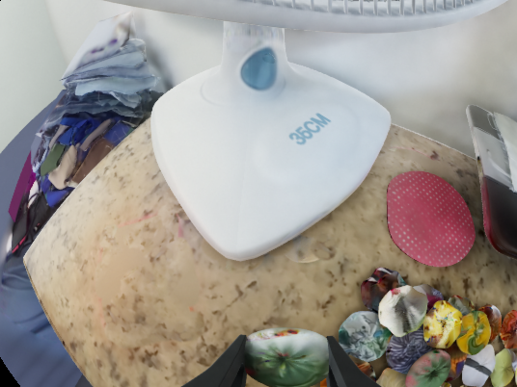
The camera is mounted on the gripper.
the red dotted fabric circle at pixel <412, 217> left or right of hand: right
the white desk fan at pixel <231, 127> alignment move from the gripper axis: left 4.6 centimeters, up 10.5 centimeters
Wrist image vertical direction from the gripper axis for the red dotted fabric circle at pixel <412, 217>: up
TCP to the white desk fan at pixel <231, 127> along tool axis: 11.1 centimeters
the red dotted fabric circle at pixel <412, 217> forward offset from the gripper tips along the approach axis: 9.8 centimeters
